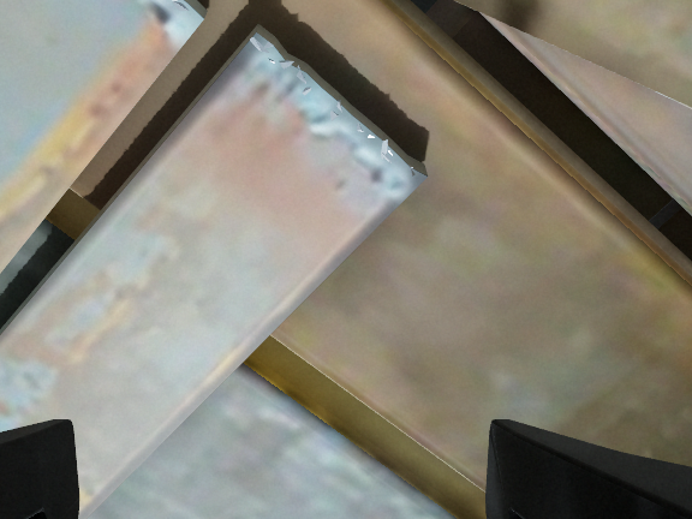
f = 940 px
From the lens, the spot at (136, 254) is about 186 millimeters away.
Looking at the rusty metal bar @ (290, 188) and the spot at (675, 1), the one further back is the rusty metal bar @ (290, 188).
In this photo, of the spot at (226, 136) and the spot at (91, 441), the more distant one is the spot at (91, 441).
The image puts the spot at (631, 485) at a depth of 77 millimeters.
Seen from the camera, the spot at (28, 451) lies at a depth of 108 millimeters.
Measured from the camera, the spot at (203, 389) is 201 millimeters away.
